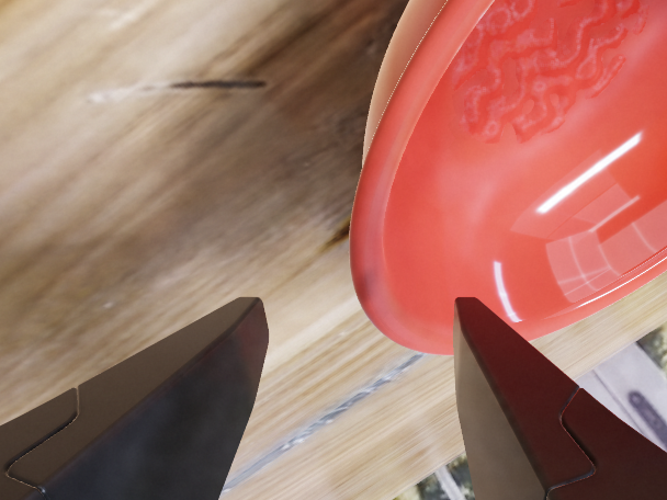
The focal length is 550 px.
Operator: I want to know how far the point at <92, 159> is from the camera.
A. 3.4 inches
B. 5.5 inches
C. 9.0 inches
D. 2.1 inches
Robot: B
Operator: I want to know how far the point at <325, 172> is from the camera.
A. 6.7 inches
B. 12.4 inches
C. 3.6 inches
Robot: A
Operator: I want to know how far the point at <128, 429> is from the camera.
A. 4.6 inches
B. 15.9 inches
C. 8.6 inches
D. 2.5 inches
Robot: D
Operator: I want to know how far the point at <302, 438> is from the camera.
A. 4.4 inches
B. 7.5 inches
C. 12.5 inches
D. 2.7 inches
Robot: C
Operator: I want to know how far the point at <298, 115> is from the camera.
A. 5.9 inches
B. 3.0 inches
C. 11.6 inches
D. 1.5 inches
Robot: A
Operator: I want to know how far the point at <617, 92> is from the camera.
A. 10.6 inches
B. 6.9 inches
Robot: B
